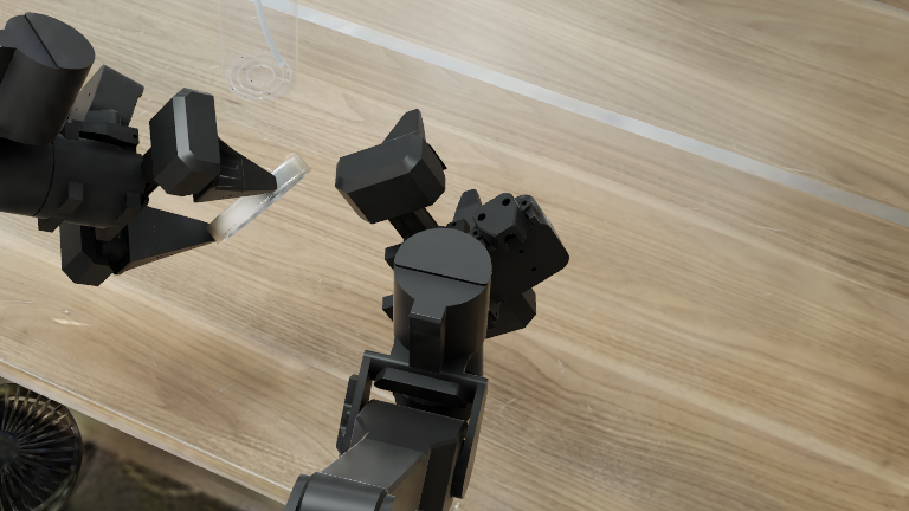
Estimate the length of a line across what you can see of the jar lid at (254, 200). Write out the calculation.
Physical size ≈ 8.4 cm
Edges: (211, 235), (305, 161)
Size in the image = √((305 − 211)² + (235 − 161)²) = 120 px
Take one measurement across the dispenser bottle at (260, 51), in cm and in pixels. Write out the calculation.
Physical size ≈ 6.7 cm
Edges: (221, 51), (297, 51)
Size in the image = 297 − 221 = 76 px
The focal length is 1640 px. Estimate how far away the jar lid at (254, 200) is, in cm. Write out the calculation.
Distance from the camera = focal length × physical size ÷ size in the image = 1640 × 8.4 ÷ 120 = 114.8 cm
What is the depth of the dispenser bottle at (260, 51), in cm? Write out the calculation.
Distance from the camera = focal length × physical size ÷ size in the image = 1640 × 6.7 ÷ 76 = 144.6 cm
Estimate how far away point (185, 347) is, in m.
1.298
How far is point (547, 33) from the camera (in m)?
1.534
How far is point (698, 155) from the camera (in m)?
1.443
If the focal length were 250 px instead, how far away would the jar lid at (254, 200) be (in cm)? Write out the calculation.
Distance from the camera = focal length × physical size ÷ size in the image = 250 × 8.4 ÷ 120 = 17.5 cm
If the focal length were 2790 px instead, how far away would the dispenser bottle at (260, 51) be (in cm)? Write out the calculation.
Distance from the camera = focal length × physical size ÷ size in the image = 2790 × 6.7 ÷ 76 = 246.0 cm
